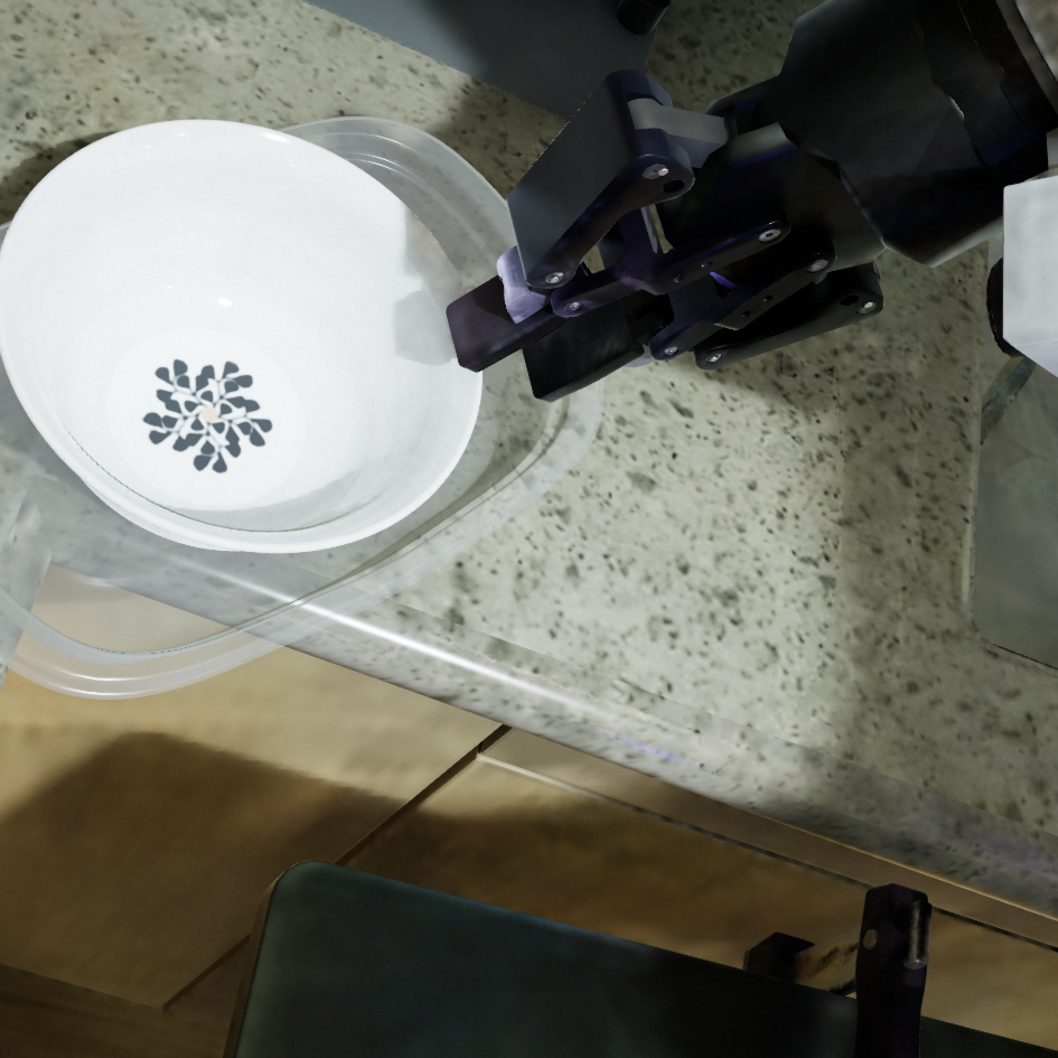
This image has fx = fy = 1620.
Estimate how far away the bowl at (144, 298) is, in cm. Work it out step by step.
Real span ≈ 14.6 cm
Edge pixels: (62, 161), (413, 511)
Apparent span = √((413 − 62)² + (511 − 161)²) = 496 px
Depth = focal length × real span / apparent span = 1620 × 14.6 / 496 = 47.7 cm
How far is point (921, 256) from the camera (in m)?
0.413
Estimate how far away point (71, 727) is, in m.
0.705
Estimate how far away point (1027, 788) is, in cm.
59.6
